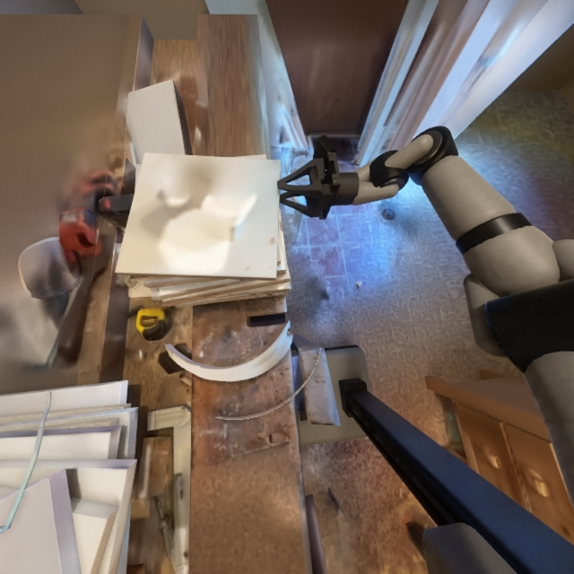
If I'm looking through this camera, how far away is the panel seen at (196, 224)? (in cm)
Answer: 30.5 cm or so.
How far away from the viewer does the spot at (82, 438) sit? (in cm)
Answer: It's 28.0 cm away.
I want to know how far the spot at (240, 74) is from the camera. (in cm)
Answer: I'd estimate 59.5 cm.
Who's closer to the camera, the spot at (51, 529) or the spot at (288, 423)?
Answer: The spot at (51, 529) sits closer.
